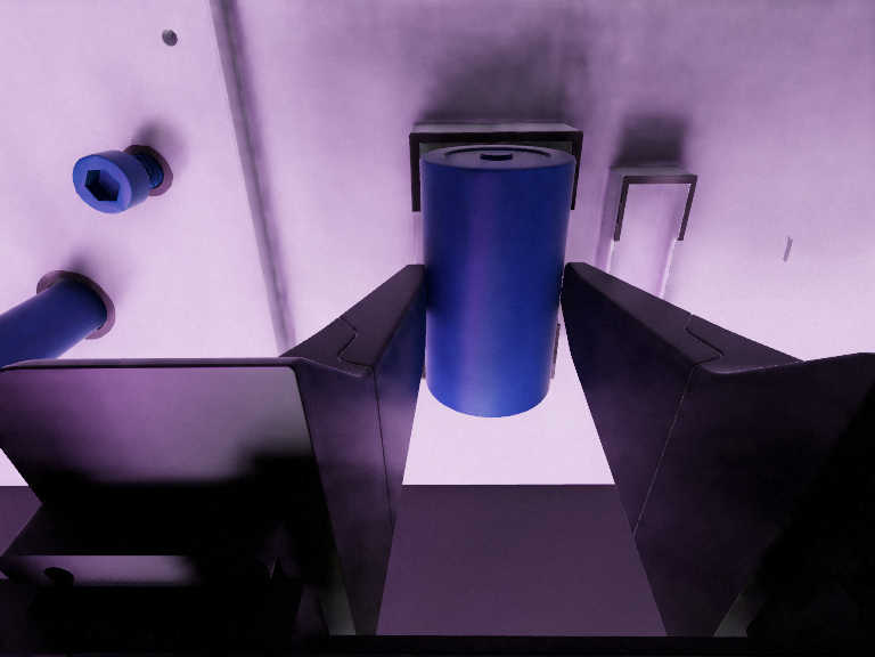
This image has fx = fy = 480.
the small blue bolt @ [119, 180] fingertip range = 85 millimeters
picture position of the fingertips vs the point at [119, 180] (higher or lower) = lower
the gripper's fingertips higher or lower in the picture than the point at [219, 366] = higher
